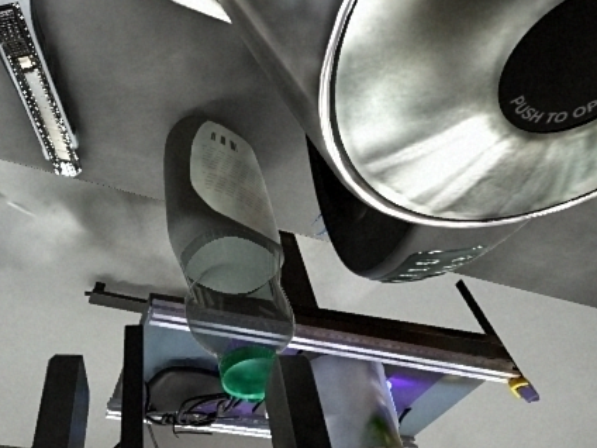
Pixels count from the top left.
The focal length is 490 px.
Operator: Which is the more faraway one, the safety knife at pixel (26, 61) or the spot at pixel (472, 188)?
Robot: the safety knife at pixel (26, 61)
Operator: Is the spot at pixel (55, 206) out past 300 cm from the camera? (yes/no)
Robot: no
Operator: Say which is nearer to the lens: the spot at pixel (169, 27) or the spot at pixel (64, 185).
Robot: the spot at pixel (169, 27)
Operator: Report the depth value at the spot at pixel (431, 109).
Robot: 13.6 cm
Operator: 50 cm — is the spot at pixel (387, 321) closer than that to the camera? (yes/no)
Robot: no
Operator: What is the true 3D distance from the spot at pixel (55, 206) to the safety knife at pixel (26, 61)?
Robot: 124.3 cm
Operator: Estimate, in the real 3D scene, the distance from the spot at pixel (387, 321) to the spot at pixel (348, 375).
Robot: 11.9 cm
